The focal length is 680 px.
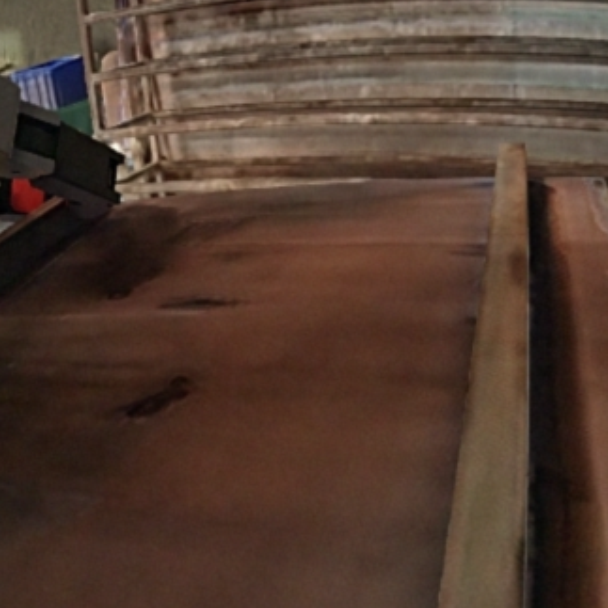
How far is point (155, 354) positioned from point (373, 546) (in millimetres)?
179

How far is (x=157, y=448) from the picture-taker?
0.274 meters

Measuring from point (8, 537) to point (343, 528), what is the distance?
5.26 inches

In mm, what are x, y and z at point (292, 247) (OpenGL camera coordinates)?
(-8, 37, -445)

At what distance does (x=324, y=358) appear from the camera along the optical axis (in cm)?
31.4

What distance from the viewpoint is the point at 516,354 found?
0.235m

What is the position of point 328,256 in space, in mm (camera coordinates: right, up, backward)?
(15, 29, -421)

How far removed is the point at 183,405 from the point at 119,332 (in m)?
0.098

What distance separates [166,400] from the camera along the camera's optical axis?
0.306m

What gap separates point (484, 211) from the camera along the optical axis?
1.482ft

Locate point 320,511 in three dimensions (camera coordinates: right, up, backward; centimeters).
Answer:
(0.4, -7.1, -22.5)

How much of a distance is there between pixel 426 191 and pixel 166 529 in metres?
0.354

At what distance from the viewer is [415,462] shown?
0.238 meters

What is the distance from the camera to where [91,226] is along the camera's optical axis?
0.574 metres

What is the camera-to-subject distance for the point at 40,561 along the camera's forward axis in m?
0.224

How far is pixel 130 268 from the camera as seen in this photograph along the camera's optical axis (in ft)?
1.523
